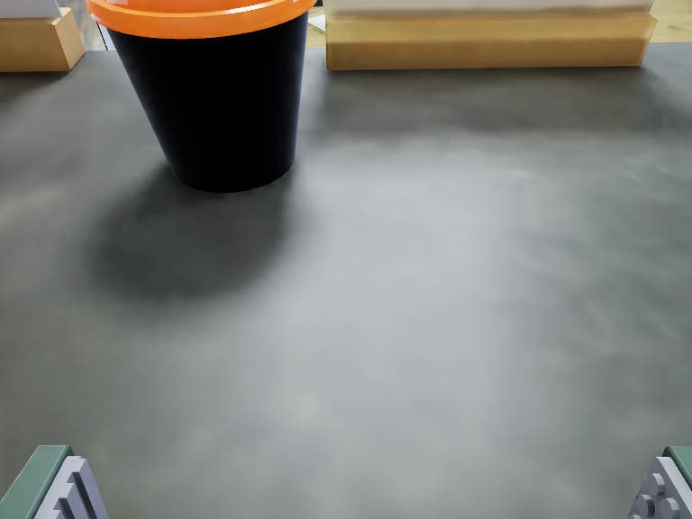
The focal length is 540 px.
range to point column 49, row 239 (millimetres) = 230
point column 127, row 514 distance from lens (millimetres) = 147
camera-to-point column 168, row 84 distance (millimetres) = 210
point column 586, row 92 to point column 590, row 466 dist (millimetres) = 248
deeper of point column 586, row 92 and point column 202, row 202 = point column 586, row 92
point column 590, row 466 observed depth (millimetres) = 156
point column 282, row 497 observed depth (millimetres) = 150
